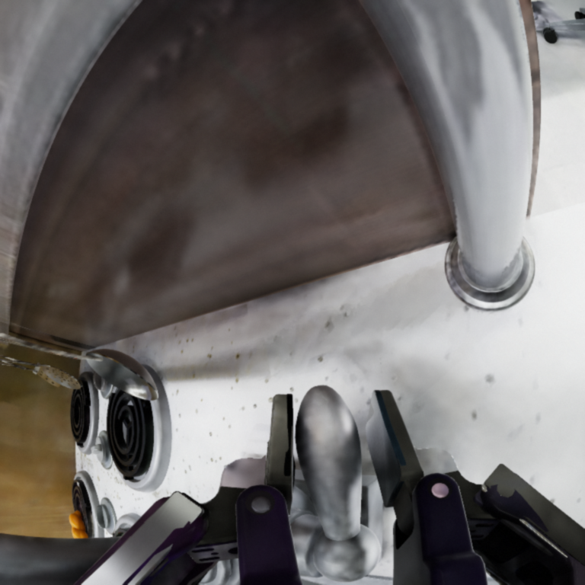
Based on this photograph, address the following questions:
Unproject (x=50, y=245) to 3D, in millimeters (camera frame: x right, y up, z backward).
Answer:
(-133, 26, -119)

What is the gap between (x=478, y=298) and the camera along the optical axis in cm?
11.1

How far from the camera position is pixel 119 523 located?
0.207 m

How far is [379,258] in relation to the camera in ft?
0.485

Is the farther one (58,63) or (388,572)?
(388,572)

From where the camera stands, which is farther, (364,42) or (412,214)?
(412,214)

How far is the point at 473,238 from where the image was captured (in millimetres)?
77

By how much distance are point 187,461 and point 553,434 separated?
0.768ft

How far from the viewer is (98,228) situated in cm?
11.2

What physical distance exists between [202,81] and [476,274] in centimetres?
11.6

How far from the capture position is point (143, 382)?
13.1 cm

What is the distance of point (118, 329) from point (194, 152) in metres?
0.264

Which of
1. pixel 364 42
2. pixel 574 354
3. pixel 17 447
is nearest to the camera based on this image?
pixel 364 42

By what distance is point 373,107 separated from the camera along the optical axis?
6.7 cm

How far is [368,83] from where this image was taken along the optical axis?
0.060 metres

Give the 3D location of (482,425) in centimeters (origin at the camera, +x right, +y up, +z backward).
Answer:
(8.2, -5.7, -9.7)

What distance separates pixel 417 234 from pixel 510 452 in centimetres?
10.9
